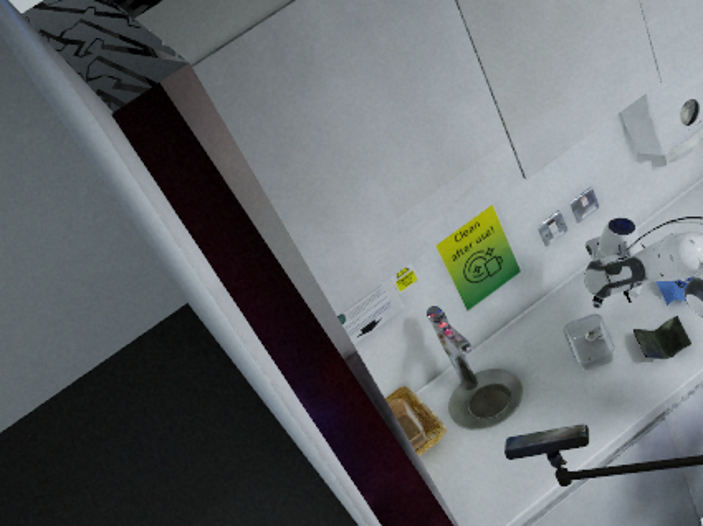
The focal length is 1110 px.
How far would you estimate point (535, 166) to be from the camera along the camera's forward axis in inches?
106.93

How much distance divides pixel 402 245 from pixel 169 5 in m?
0.81

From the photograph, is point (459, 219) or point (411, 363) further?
point (411, 363)

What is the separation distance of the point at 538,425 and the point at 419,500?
536 mm

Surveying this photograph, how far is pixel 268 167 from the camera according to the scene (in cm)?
237.8

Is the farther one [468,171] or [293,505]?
[293,505]

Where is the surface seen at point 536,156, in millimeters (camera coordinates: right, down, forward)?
(455, -262, 2705)

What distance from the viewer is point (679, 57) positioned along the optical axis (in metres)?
2.79

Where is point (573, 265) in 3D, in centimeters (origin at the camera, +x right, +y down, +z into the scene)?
(67.2, 0.7, 333.0)

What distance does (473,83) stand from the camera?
253.1cm

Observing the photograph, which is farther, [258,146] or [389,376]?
[389,376]

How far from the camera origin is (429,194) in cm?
260.5

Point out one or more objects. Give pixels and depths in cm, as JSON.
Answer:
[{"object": "clear plastic container", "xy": [578, 341], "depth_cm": 314.2}]

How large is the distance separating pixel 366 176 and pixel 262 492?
2.32 m

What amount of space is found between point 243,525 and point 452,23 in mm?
2591

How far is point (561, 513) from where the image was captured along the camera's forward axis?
2862 mm

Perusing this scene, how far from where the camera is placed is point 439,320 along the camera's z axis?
301.1 cm

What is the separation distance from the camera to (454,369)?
3.26m
